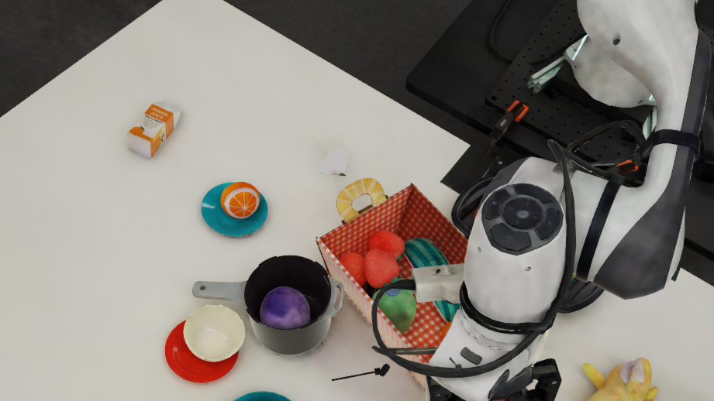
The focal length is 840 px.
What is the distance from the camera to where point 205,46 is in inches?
57.48

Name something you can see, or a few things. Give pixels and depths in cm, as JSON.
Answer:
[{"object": "cream round dish", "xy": [213, 336], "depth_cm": 112.6}, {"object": "toy juice carton", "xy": [156, 114], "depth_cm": 129.6}, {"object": "black pot", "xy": [277, 268], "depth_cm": 114.5}, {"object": "plush orange", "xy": [236, 197], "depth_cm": 121.8}, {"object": "plush strawberry", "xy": [381, 266], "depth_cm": 116.0}]

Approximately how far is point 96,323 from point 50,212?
19.7cm

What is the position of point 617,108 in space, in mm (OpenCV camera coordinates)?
(443, -156, 1429)

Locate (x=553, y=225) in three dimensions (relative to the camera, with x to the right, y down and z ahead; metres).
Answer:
(0.165, 0.021, 0.704)

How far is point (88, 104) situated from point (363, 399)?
64.3 cm

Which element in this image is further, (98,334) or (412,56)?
(412,56)

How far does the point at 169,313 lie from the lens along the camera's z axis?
1.143m

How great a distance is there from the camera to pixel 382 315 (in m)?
1.084

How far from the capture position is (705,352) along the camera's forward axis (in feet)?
4.116

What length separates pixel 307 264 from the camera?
1.133 meters

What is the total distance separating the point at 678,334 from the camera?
1.266 metres

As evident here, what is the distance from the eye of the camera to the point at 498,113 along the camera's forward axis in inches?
57.17

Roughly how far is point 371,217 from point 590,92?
49.4 cm

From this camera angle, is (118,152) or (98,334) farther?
(118,152)

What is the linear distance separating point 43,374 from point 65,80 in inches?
20.36

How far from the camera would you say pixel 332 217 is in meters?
1.287

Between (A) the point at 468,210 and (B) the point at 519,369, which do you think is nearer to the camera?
(B) the point at 519,369
